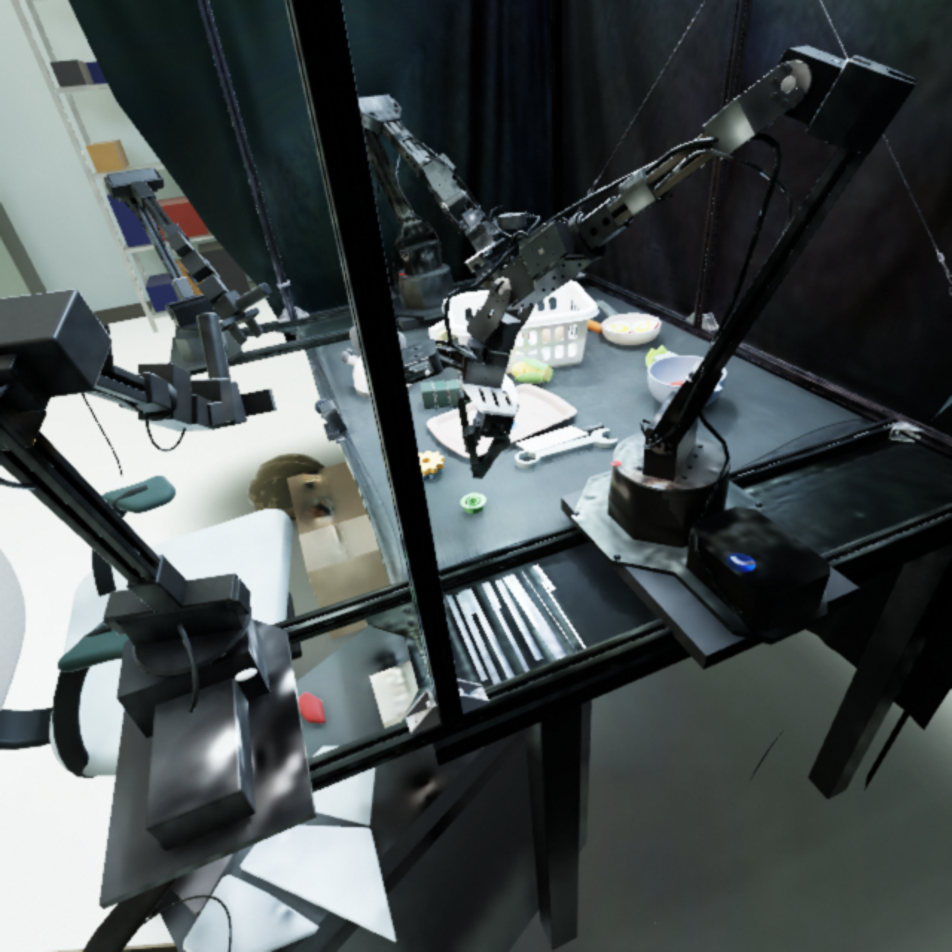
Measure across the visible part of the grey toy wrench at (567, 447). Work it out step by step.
Real size ≈ 14.5 cm
Endpoints: (514, 461), (605, 438)
Size in pixels = √((605 - 514)² + (461 - 438)²) = 94 px
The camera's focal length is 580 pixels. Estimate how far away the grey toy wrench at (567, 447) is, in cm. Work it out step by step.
Depth = focal length × real size / size in pixels = 580 × 14.5 / 94 = 89.5 cm
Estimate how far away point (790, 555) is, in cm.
54.3
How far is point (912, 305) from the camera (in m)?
0.788
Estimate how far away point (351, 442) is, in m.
0.963
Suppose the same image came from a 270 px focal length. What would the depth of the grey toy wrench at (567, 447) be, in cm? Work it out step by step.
Depth = focal length × real size / size in pixels = 270 × 14.5 / 94 = 41.6 cm
